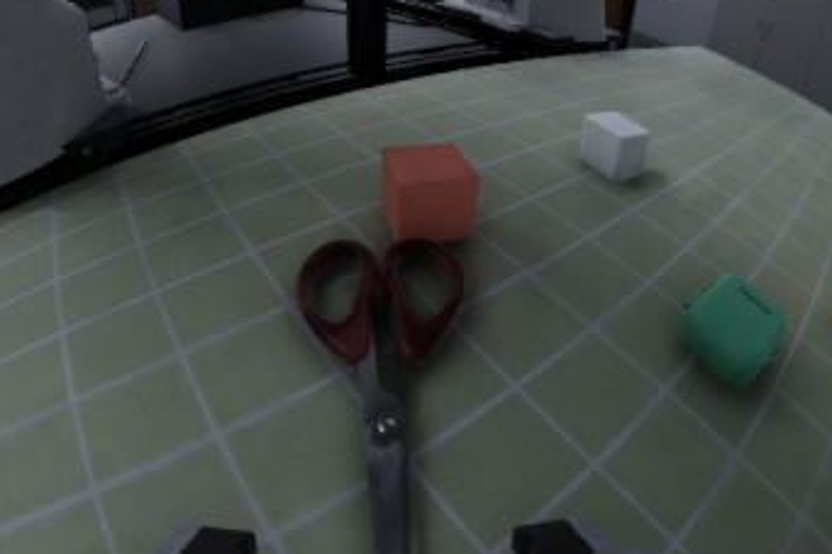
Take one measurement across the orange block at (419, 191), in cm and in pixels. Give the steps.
Real size ≈ 4.2 cm
Edge pixels: (383, 191), (477, 191)
Size in the image = 477 - 383 = 94 px
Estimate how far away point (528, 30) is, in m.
0.474
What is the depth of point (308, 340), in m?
0.171
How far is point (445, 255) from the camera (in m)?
0.192
